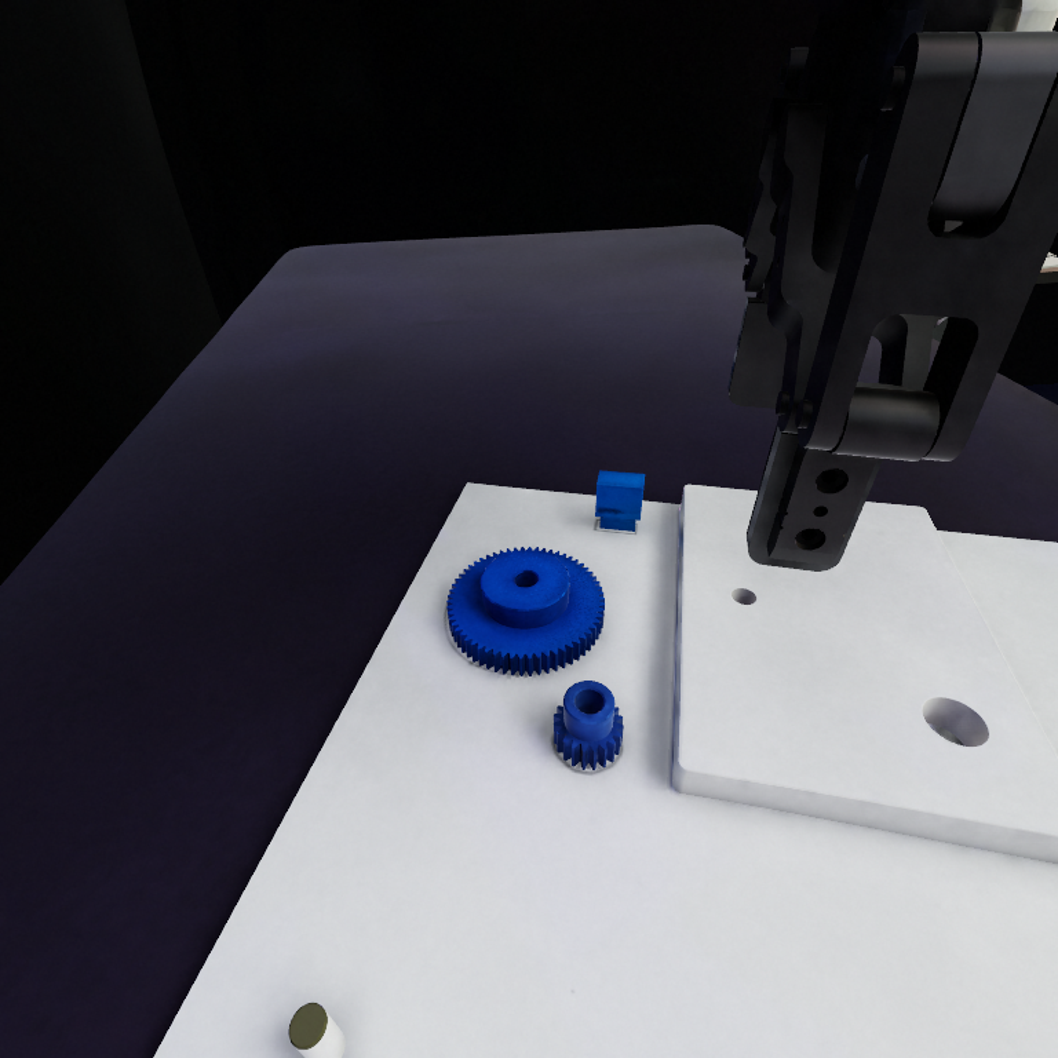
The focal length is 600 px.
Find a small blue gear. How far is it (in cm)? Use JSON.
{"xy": [587, 701], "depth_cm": 18.9}
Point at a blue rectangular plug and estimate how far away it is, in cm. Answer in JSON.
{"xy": [617, 499], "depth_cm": 26.9}
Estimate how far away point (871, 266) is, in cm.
8.9
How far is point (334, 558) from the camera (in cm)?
28.1
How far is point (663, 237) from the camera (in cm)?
79.9
